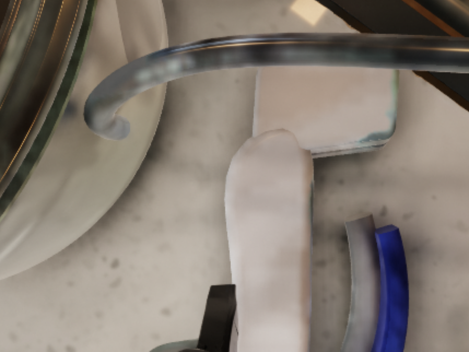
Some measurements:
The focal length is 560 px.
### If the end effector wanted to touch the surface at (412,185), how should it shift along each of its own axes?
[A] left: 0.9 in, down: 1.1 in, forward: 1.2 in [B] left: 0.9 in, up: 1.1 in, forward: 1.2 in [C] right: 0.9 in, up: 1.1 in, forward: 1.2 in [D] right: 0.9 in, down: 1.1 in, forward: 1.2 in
C

